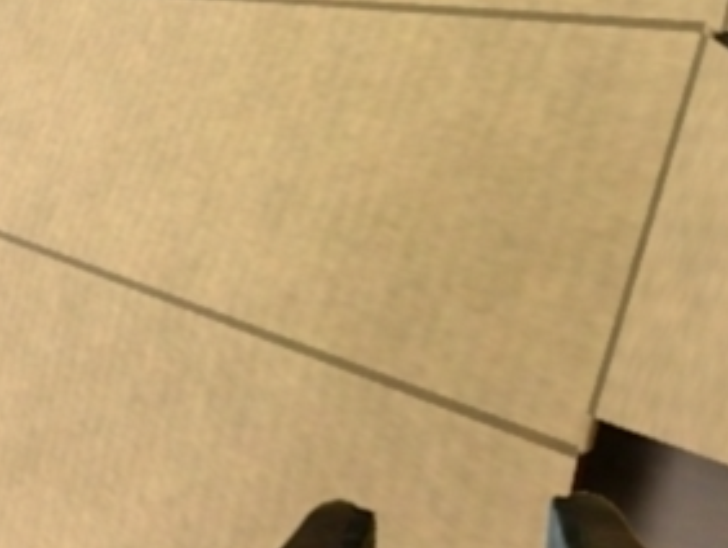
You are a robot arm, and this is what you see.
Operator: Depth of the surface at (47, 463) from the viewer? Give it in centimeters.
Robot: 26.1
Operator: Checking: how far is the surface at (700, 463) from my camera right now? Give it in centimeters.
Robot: 16.3
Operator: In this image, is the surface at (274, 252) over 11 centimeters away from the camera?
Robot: yes
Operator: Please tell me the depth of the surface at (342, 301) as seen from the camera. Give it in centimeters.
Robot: 20.2
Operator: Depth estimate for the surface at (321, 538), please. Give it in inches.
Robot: 3.4
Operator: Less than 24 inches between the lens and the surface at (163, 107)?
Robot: yes
